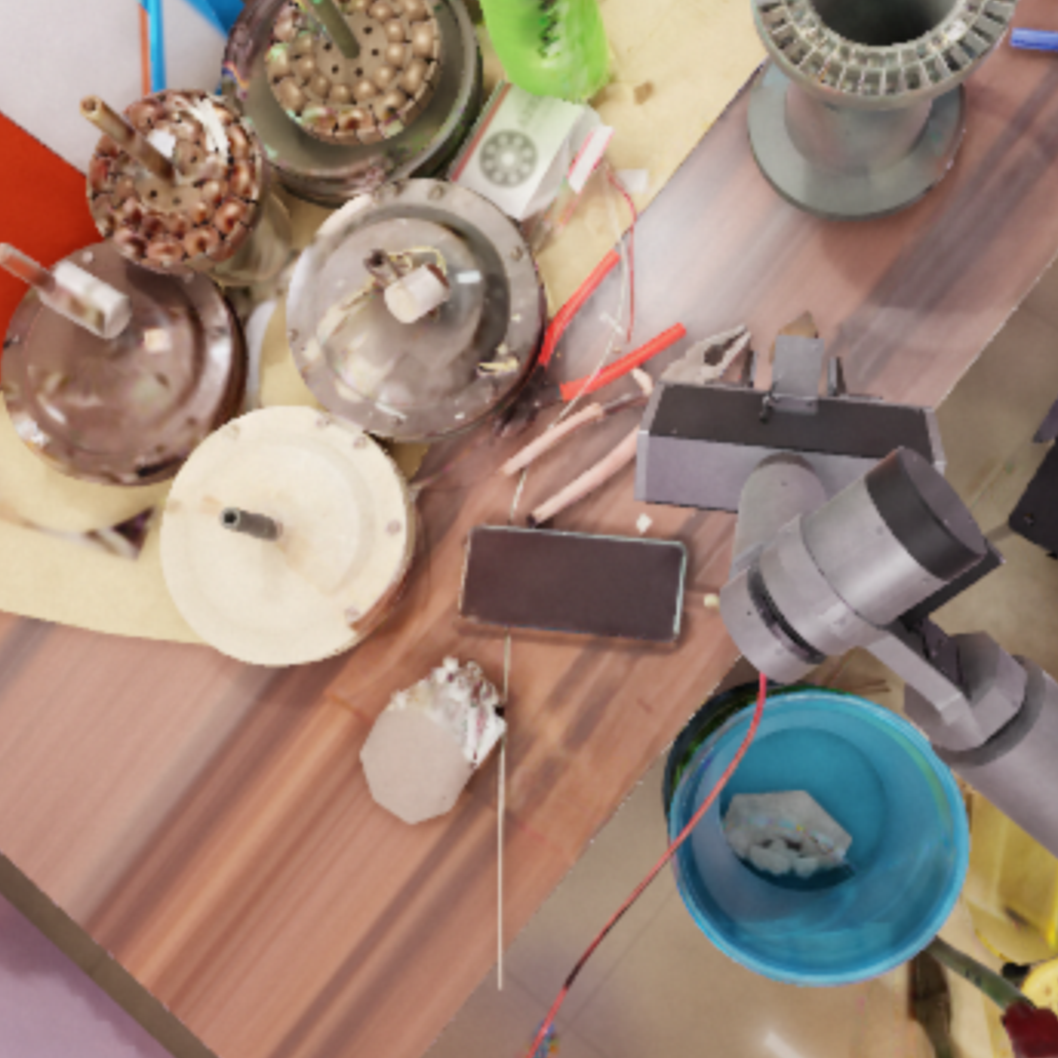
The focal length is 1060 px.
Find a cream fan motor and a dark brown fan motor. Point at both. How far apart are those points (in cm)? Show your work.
Cream fan motor: pixel (290, 493), depth ~ 75.9 cm
Dark brown fan motor: pixel (469, 318), depth ~ 74.0 cm
Difference across the image ~ 17.7 cm
Depth difference = 75.9 - 74.0 = 1.9 cm
Total distance = sqrt(difference across the image**2 + depth difference**2) = sqrt(17.7**2 + 1.9**2) = 17.8 cm
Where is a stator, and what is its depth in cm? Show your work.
Pixel: (192, 170)
Edge pixels: (180, 89), (194, 273)
Size in the image = sqrt((194 - 180)**2 + (273 - 89)**2) = 185 px
Real size ~ 12.7 cm
Distance = focal length * real size / size in the image = 1060 * 12.7 / 185 = 72.8 cm
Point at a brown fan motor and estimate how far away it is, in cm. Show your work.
Pixel: (87, 352)
Edge pixels: (0, 367), (248, 360)
Size in the image = sqrt((248 - 0)**2 + (367 - 360)**2) = 248 px
Real size ~ 18.7 cm
Distance = focal length * real size / size in the image = 1060 * 18.7 / 248 = 79.9 cm
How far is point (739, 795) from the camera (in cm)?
119.3
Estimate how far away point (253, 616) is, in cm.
75.7
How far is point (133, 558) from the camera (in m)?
0.830
